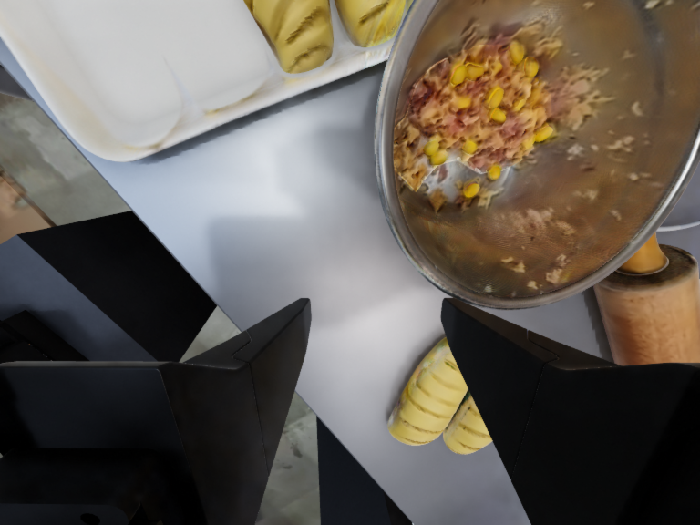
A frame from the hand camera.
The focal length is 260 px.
Depth-wise, which is further back, point x=402, y=336 or point x=440, y=129?
point x=402, y=336

Compute the depth of the pastry @ x=417, y=423 in camera coordinates. Report lengths in mm.
234

Range to point x=475, y=127 in mm?
180

Between the pastry @ x=417, y=423 and point x=475, y=127, what's the distance in mm?
244

Can you tell me whether point x=229, y=182 or point x=496, y=390 is closer to the camera?
point x=496, y=390

